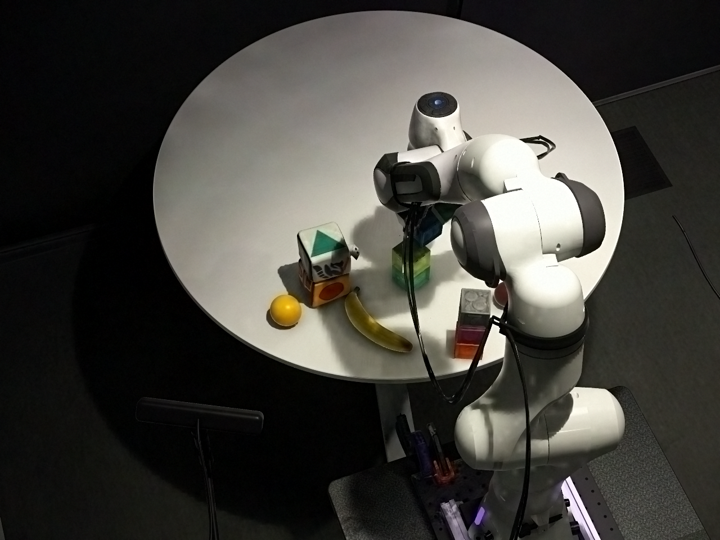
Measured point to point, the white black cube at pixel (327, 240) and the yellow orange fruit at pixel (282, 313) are 17 centimetres apart.
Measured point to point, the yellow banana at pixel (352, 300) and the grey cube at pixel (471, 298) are 27 centimetres apart.
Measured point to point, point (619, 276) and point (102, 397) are 142 centimetres apart.
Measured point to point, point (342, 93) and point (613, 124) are 122 centimetres apart.
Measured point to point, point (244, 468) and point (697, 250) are 139 centimetres apart.
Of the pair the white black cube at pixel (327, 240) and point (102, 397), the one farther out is point (102, 397).
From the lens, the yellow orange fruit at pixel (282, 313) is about 241 centimetres away.
